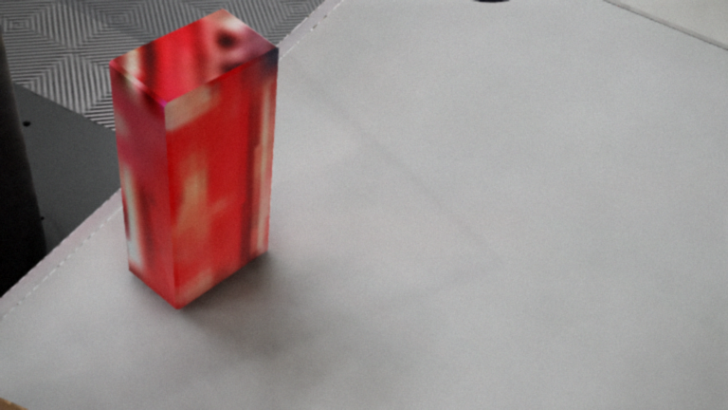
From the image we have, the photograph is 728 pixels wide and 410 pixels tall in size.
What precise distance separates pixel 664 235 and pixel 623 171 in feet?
0.120

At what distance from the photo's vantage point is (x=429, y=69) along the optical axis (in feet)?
1.293

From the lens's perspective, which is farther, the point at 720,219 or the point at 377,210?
the point at 720,219

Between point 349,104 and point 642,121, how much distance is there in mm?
137

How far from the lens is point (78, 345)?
27.1cm

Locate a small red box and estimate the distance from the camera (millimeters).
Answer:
[202,203], 256 millimeters

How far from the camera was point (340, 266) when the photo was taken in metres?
0.308

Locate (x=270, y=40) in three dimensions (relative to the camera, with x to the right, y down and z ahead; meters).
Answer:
(-0.241, -0.424, 2.179)

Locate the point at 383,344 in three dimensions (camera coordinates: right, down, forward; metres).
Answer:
(0.007, 0.048, 0.288)

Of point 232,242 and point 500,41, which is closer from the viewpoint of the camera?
point 232,242

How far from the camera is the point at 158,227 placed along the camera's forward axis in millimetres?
259

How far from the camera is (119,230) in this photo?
1.000ft

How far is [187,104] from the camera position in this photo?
0.732 ft

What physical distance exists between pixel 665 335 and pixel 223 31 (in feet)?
0.626

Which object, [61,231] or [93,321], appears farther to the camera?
[61,231]

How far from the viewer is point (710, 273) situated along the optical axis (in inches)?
13.07

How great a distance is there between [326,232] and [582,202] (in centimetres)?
10.9

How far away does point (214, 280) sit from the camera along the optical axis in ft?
0.952
